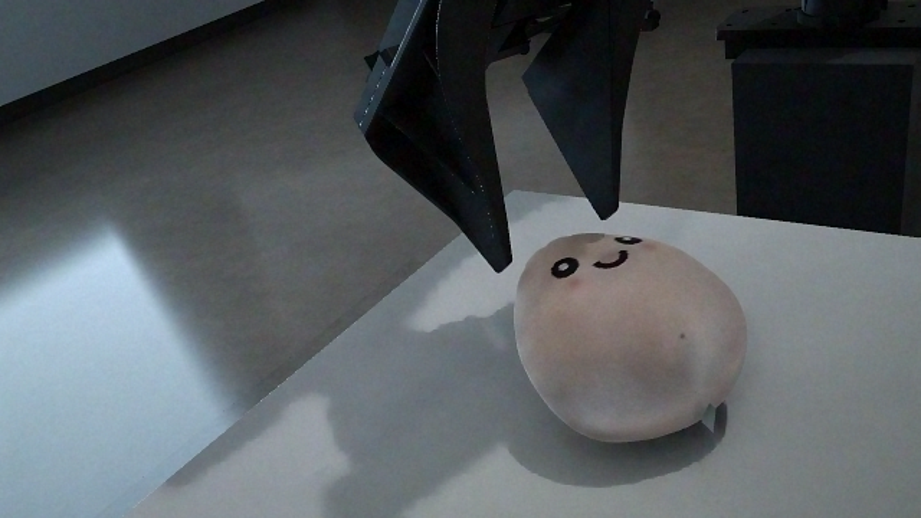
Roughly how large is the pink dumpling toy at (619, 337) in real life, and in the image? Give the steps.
Real size ≈ 8.9 cm
Edge pixels: (515, 337), (746, 337)
Size in pixels = 746 - 515 = 231 px
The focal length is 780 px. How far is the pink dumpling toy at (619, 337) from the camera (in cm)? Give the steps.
Depth = focal length · real size / size in pixels = 780 · 8.9 / 231 = 30.1 cm
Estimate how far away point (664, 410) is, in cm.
29.1
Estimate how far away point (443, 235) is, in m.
2.125
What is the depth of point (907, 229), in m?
0.698
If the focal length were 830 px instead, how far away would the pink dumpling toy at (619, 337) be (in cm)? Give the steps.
Depth = focal length · real size / size in pixels = 830 · 8.9 / 231 = 32.0 cm
